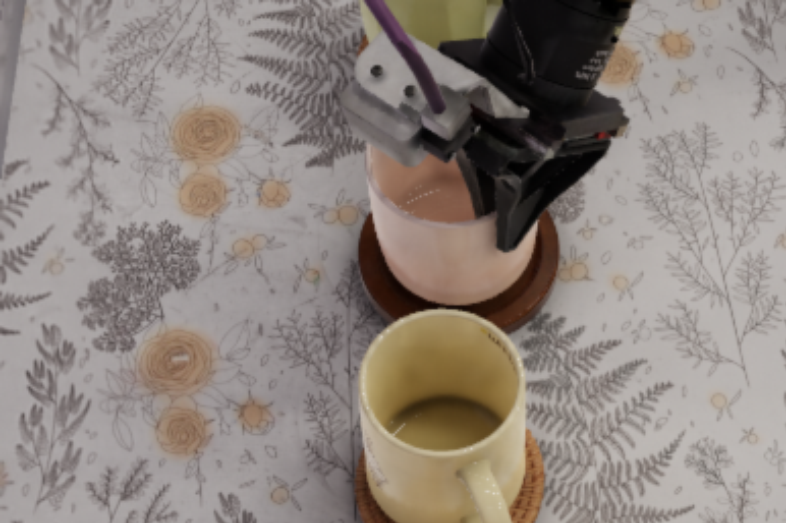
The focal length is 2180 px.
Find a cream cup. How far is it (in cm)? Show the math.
Position in the image: (448, 365)
Edge pixels: (362, 441), (524, 441)
Size in the image = 524 - 362 = 162 px
Actual size: about 8.0 cm
Distance from the camera = focal length * actual size / size in the image = 2180 * 8.0 / 162 = 107.7 cm
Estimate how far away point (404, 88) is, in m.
0.965
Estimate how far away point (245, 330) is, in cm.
118.5
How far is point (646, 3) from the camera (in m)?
1.299
